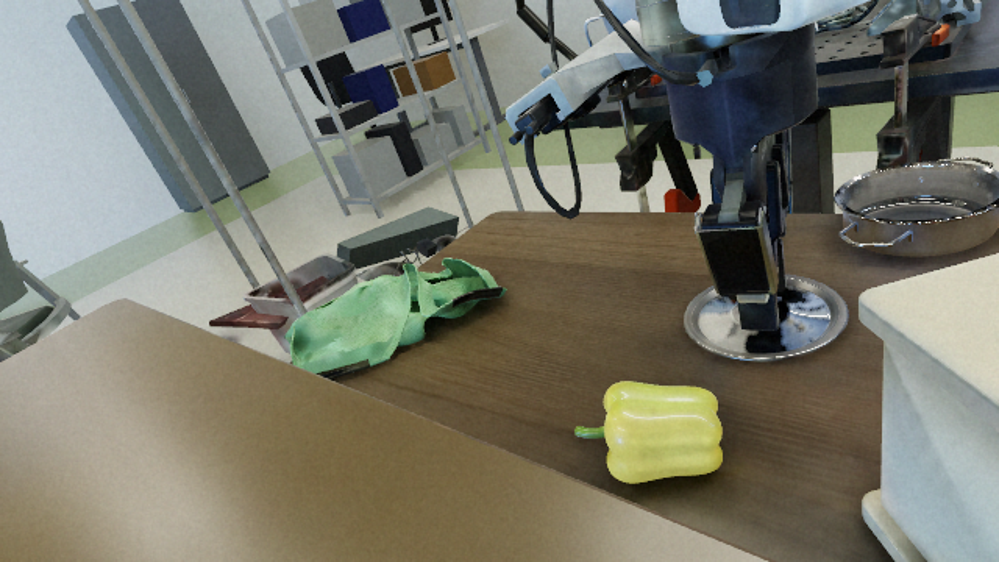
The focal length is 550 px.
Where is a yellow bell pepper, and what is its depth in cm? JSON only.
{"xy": [656, 448], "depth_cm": 26.6}
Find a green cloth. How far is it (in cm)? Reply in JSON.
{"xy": [342, 330], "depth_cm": 48.0}
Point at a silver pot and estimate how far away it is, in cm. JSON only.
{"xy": [921, 194], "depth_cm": 42.6}
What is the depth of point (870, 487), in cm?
24.7
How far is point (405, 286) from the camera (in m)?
0.51
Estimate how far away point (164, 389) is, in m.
0.26
